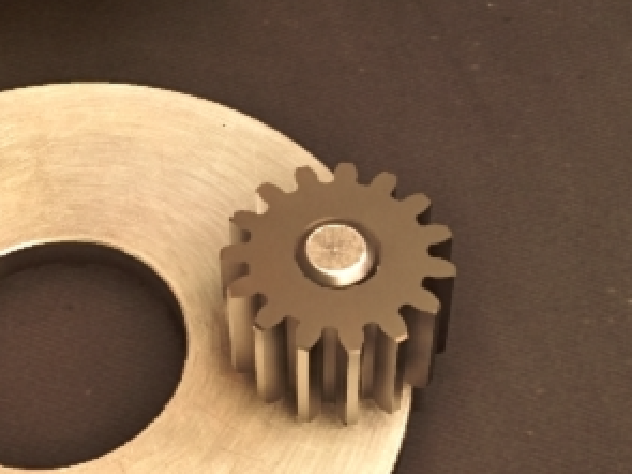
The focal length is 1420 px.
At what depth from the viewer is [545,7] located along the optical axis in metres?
0.339

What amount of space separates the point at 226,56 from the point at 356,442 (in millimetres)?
109

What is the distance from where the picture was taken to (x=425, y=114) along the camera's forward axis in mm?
319

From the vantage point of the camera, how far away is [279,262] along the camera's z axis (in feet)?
0.830

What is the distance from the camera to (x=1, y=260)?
28.7 centimetres

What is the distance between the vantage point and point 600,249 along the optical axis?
0.296 meters

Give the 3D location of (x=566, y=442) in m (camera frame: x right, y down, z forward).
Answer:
(0.047, 0.038, 0.269)

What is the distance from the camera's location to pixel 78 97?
0.311 metres

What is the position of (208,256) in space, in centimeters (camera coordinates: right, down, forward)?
(-2.1, 0.4, 28.5)

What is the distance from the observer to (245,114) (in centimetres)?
30.8

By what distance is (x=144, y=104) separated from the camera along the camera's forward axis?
30.9 cm

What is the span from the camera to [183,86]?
1.062ft

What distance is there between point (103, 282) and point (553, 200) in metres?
0.096

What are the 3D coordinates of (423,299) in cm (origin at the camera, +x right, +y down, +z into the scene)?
(1.9, 1.1, 24.8)
